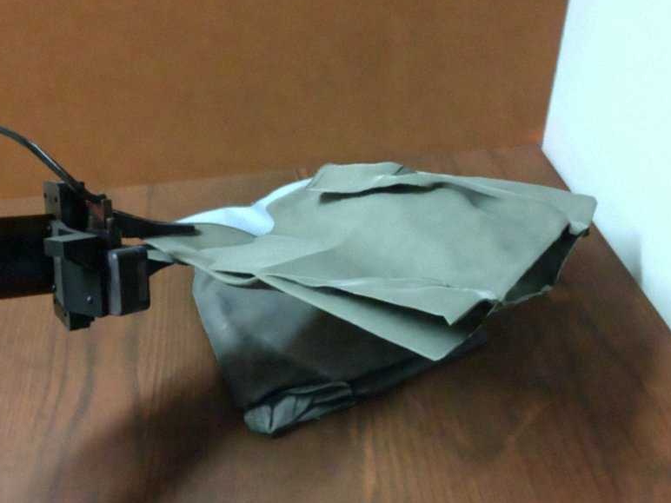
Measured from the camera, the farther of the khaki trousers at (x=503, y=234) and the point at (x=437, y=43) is the point at (x=437, y=43).
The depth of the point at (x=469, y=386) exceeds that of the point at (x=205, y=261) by 7.1 inches.
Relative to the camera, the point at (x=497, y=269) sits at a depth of 19.4 inches.
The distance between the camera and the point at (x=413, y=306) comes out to 16.2 inches.
